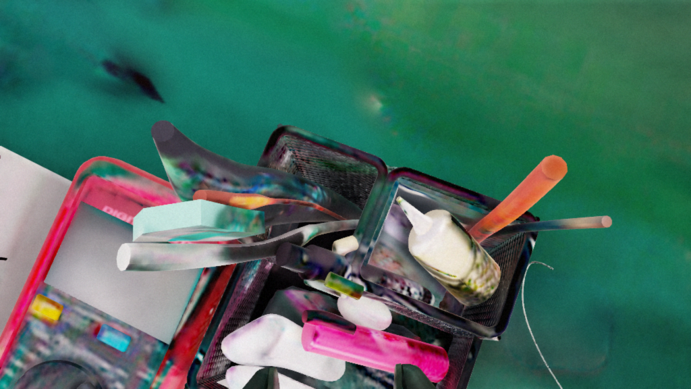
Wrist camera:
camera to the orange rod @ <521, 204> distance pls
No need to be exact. That's 0.16m.
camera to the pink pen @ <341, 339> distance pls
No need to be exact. That's 0.22m.
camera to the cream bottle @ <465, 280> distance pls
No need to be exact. That's 0.20m.
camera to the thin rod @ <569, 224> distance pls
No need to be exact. That's 0.16m.
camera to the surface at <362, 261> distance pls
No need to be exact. That's 0.19m.
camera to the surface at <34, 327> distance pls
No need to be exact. That's 0.23m.
